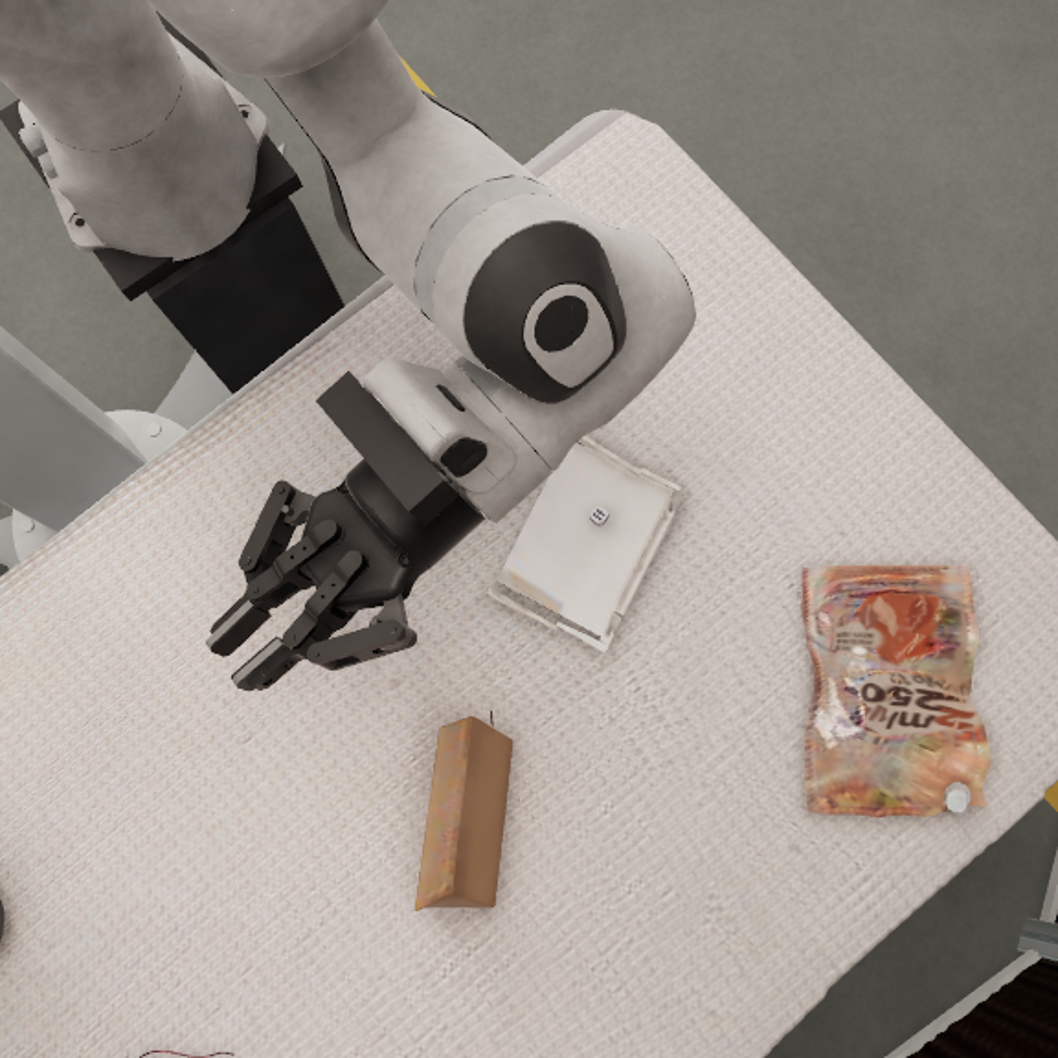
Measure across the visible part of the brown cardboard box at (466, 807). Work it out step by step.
Actual span: about 12.6 cm
Edges: (454, 907), (478, 718)
Span in the image = sqrt((478 - 454)^2 + (907 - 718)^2) = 191 px
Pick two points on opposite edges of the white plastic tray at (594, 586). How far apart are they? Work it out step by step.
Actual span: about 14.0 cm
Edges: (544, 626), (631, 465)
Span in the image = sqrt((631 - 544)^2 + (626 - 465)^2) = 183 px
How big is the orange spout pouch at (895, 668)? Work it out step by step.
Actual span: about 18.2 cm
Edges: (893, 566), (898, 815)
Span in the image = sqrt((898 - 893)^2 + (815 - 566)^2) = 249 px
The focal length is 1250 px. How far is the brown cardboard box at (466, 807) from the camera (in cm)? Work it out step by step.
Distance = focal length * actual span / span in the image = 1250 * 12.6 / 191 = 82.5 cm
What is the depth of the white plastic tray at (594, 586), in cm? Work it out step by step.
Distance = focal length * actual span / span in the image = 1250 * 14.0 / 183 = 95.6 cm
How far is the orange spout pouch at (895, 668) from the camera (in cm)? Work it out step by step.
Distance = focal length * actual span / span in the image = 1250 * 18.2 / 249 = 91.4 cm
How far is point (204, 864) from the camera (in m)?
0.906
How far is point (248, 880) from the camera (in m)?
0.902
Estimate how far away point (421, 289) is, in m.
0.651
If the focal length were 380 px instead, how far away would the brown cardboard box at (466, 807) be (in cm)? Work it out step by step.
Distance = focal length * actual span / span in the image = 380 * 12.6 / 191 = 25.1 cm
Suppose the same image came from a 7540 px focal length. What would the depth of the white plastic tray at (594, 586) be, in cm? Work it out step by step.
Distance = focal length * actual span / span in the image = 7540 * 14.0 / 183 = 576.8 cm
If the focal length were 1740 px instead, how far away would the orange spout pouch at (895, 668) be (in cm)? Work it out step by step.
Distance = focal length * actual span / span in the image = 1740 * 18.2 / 249 = 127.2 cm
